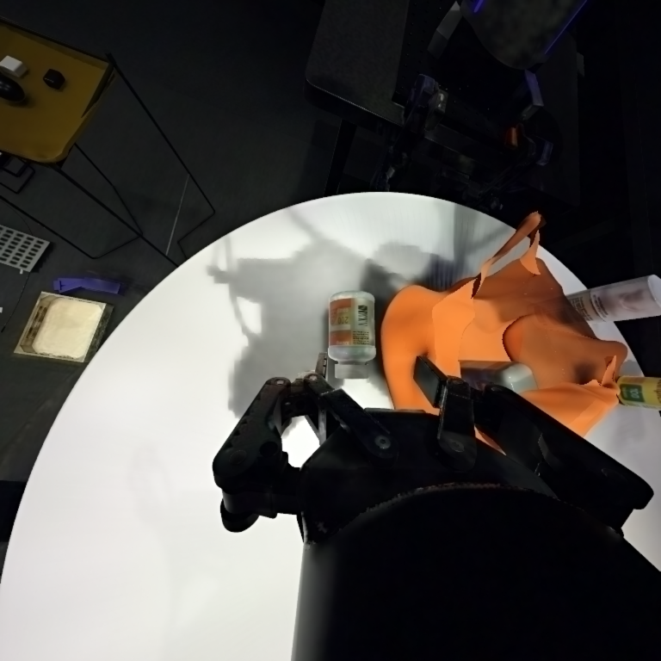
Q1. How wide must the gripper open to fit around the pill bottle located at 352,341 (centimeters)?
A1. Around 5.2 cm, I'd say.

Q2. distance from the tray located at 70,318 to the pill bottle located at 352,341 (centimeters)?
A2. It's about 161.3 cm.

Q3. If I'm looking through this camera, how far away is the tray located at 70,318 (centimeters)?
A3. 105.7 cm.

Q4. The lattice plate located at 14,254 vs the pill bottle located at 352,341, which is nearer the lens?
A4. the pill bottle

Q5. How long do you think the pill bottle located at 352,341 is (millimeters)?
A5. It measures roughly 81 mm.

